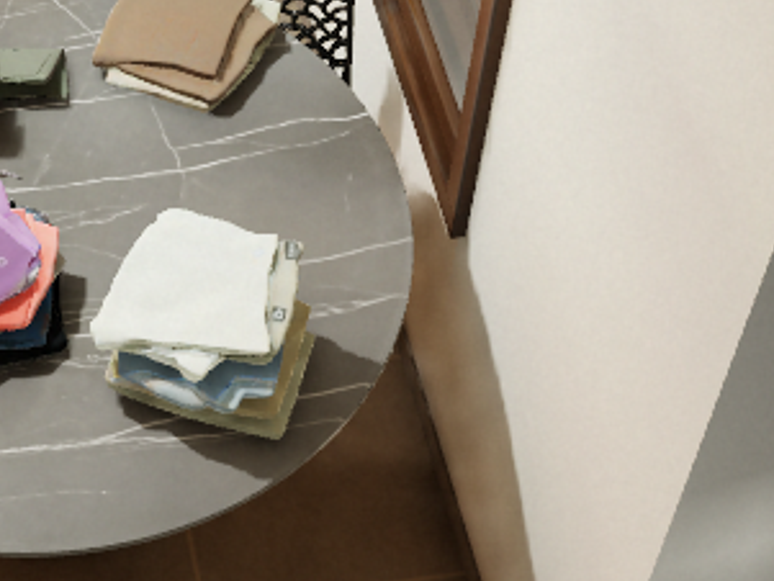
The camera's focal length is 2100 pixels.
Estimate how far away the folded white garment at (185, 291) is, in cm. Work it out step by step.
True size ≈ 28.9 cm
Opposite edges: (119, 269), (289, 326)
Size in the image = √((289 − 119)² + (326 − 269)²) = 179 px
Distance from the camera = focal length × true size ÷ size in the image = 2100 × 28.9 ÷ 179 = 339.1 cm
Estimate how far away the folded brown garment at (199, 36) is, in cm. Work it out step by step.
True size ≈ 26.8 cm
Opposite edges: (113, 7), (251, 54)
Size in the image = √((251 − 113)² + (54 − 7)²) = 146 px
Distance from the camera = focal length × true size ÷ size in the image = 2100 × 26.8 ÷ 146 = 385.5 cm
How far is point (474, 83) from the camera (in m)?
3.409
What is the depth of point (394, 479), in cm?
410.4
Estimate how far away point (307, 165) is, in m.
3.610
